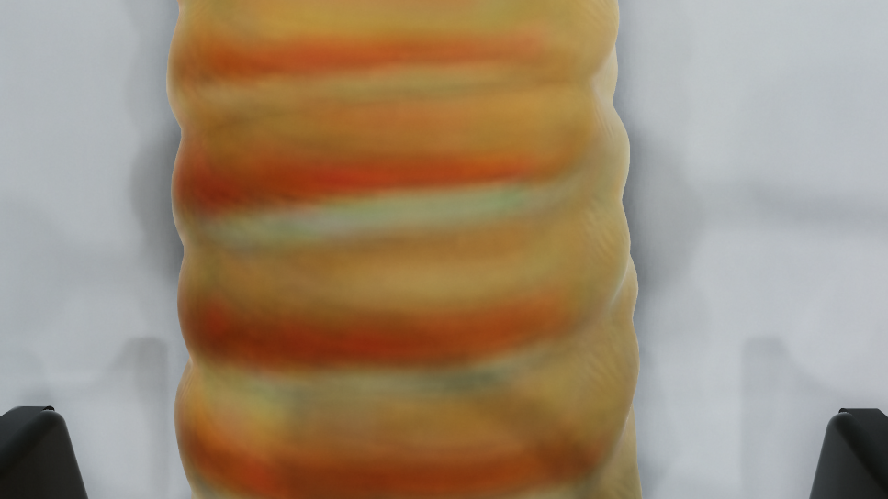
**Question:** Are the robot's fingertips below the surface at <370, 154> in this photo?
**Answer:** Yes

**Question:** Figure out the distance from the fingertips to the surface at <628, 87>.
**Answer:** Roughly 66 mm

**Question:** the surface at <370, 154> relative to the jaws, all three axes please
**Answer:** Left by 8 mm / up by 41 mm / forward by 6 mm

